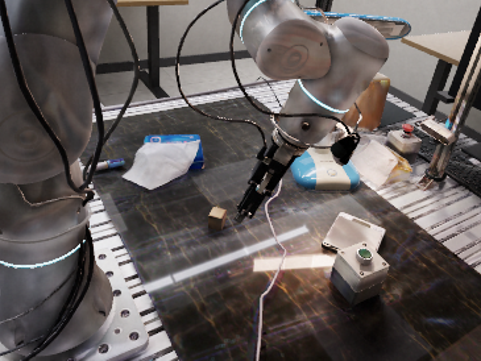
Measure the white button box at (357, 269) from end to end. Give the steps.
Real size ~ 10.4 cm
Opposite edges: (341, 250), (377, 293)
Size in the image = sqrt((377 - 341)**2 + (293 - 250)**2) = 56 px
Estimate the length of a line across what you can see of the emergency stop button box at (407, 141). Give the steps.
Real size ~ 8.6 cm
Opposite edges: (393, 131), (418, 150)
Size in the image = sqrt((418 - 393)**2 + (150 - 131)**2) = 31 px
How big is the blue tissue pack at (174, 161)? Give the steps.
Real size ~ 16.9 cm
Opposite edges: (133, 163), (204, 160)
Size in the image = sqrt((204 - 133)**2 + (163 - 160)**2) = 71 px
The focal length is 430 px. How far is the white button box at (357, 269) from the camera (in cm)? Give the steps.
Depth = focal length * real size / size in the image = 430 * 10.4 / 56 = 79.9 cm
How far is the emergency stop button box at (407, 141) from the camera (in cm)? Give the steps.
Depth = focal length * real size / size in the image = 430 * 8.6 / 31 = 119.3 cm
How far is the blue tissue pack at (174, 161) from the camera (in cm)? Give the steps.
Depth = focal length * real size / size in the image = 430 * 16.9 / 71 = 102.4 cm
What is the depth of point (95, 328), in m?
0.620
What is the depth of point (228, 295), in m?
0.748
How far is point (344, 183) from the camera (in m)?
1.044
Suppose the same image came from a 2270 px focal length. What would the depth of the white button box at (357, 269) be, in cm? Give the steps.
Depth = focal length * real size / size in the image = 2270 * 10.4 / 56 = 421.6 cm
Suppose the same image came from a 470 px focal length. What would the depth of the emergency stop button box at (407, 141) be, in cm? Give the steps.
Depth = focal length * real size / size in the image = 470 * 8.6 / 31 = 130.4 cm
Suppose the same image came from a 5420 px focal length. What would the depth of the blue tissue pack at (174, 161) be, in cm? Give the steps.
Depth = focal length * real size / size in the image = 5420 * 16.9 / 71 = 1290.1 cm
